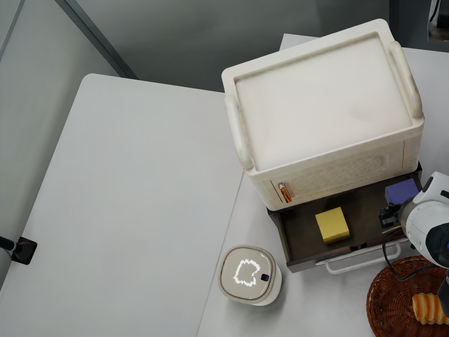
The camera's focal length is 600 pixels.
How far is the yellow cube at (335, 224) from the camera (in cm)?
133.3
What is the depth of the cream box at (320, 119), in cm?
106.2
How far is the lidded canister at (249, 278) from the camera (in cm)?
138.6
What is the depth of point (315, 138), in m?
1.15
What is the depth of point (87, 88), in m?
1.86
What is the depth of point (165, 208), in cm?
165.3
